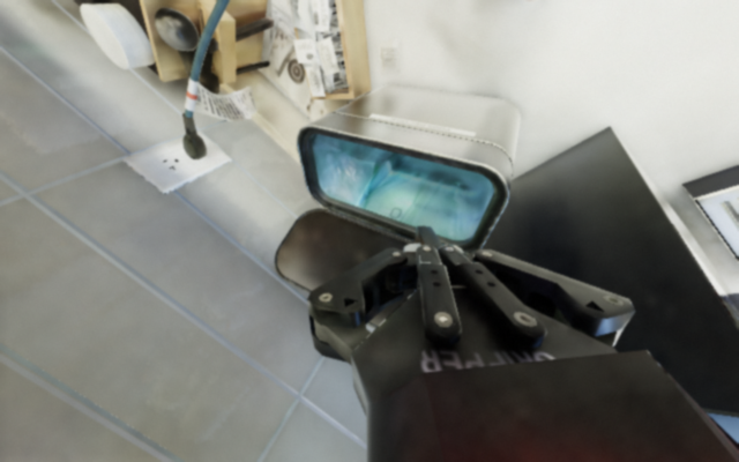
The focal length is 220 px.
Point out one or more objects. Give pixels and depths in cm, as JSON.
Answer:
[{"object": "dark teal cable", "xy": [214, 17], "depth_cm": 23.7}]

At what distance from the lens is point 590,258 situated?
0.595 feet

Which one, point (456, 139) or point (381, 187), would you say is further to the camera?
point (381, 187)

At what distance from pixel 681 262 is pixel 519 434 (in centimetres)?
20.1

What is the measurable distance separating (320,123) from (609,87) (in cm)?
34.7

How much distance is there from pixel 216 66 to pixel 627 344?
57.3 centimetres

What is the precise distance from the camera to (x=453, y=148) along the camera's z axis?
0.676ft

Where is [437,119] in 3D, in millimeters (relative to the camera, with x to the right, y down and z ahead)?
(79, -130, 258)

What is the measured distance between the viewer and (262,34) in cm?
42.4

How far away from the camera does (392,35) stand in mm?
334

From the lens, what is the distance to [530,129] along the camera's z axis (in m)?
0.327

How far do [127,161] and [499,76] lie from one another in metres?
0.531

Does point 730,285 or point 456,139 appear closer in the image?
point 456,139

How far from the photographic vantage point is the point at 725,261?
0.316 metres

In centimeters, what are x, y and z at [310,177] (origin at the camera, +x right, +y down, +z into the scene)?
(-8.3, -7.5, 30.8)

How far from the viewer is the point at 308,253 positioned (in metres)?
0.299

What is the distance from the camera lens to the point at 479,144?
0.212 m

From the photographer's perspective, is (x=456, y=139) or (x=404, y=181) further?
(x=404, y=181)
